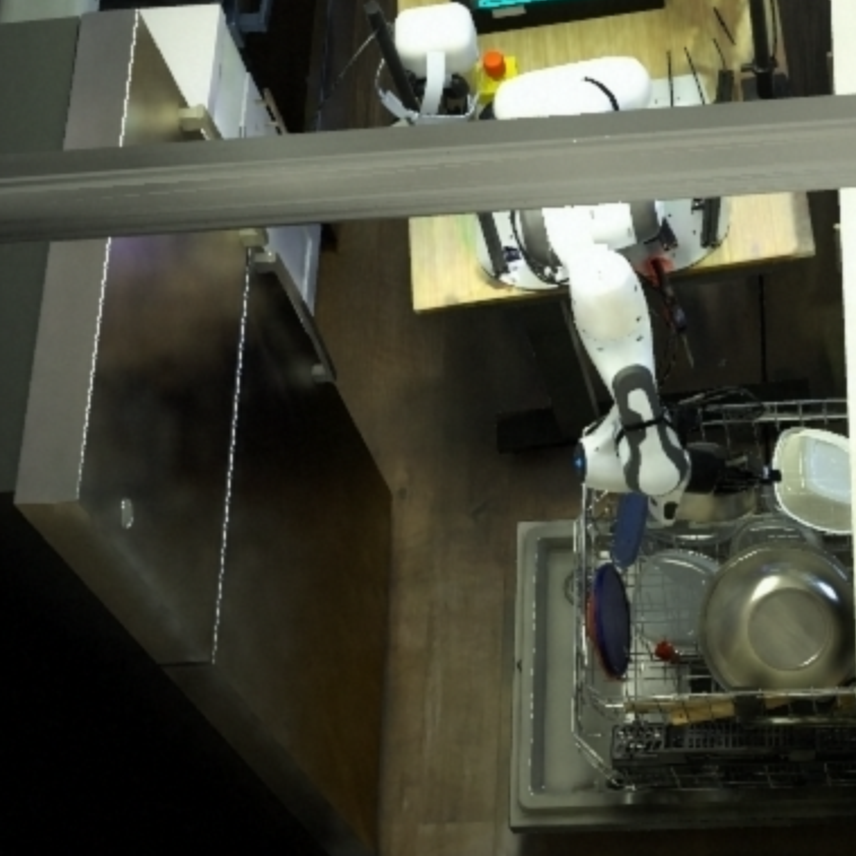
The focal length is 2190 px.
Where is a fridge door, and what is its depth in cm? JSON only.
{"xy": [276, 680], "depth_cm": 347.0}
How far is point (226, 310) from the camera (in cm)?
332.8
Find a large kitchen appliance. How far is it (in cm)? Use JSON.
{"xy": [134, 301], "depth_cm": 290.1}
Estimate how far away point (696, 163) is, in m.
1.905
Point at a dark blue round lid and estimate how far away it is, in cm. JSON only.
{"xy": [617, 613], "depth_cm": 365.9}
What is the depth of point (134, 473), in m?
2.857
